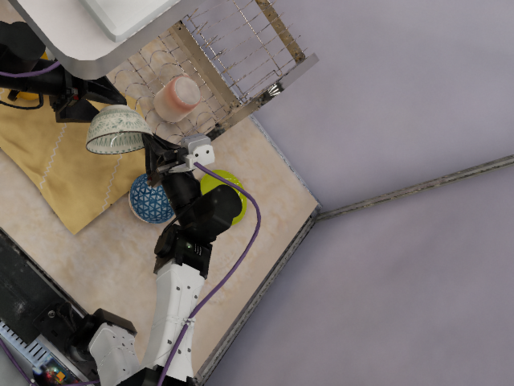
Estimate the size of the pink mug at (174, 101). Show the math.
Actual size ~ 11.9 cm
Edge pixels: (159, 115), (195, 82)
Apparent size = sqrt((195 - 159)**2 + (115 - 82)**2) = 49 px
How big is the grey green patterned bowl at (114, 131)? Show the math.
Actual size ~ 10.1 cm
Edge pixels: (88, 129), (150, 129)
Apparent size = 150 - 88 = 62 px
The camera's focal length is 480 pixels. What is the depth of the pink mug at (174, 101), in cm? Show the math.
Distance = focal length * actual size / apparent size = 480 * 11.9 / 49 = 116.6 cm
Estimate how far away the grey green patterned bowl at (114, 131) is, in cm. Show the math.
Distance = focal length * actual size / apparent size = 480 * 10.1 / 62 = 78.2 cm
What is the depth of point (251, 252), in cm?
129.8
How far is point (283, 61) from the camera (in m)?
1.29
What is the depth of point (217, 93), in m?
1.28
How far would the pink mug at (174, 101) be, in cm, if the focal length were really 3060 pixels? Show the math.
Distance = focal length * actual size / apparent size = 3060 * 11.9 / 49 = 743.1 cm
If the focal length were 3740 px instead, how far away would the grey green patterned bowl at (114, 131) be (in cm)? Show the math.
Distance = focal length * actual size / apparent size = 3740 * 10.1 / 62 = 609.3 cm
